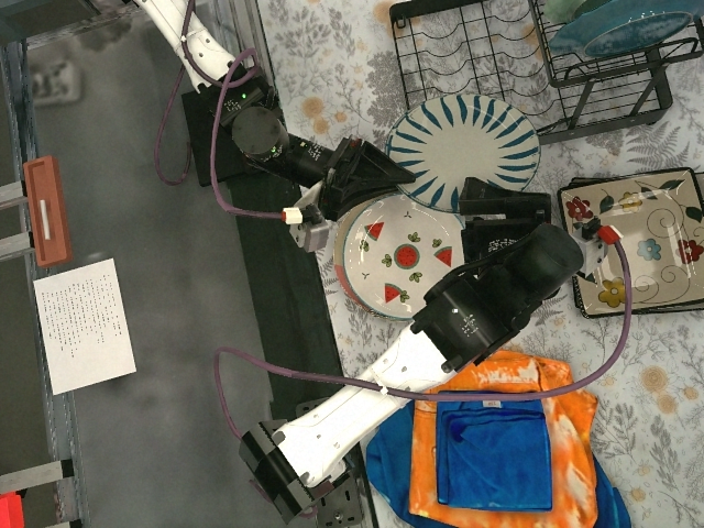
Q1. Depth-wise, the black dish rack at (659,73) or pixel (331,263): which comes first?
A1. The black dish rack at (659,73) sits closer.

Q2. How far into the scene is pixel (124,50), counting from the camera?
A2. I'd estimate 1.329m.

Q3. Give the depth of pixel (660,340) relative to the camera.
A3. Roughly 1.076m.

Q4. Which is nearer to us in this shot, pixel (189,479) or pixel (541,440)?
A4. Pixel (541,440), I think.

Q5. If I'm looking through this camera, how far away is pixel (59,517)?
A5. I'd estimate 1.175m.

